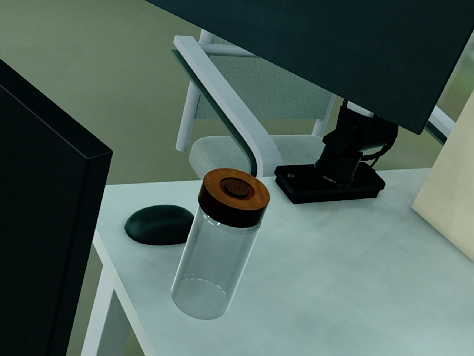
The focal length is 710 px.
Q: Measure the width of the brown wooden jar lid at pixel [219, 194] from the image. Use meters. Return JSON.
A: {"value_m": 0.077}
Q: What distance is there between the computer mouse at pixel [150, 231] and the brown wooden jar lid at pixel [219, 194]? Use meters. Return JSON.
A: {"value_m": 0.201}
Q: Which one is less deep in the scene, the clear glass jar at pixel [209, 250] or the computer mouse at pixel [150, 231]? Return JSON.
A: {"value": "clear glass jar"}
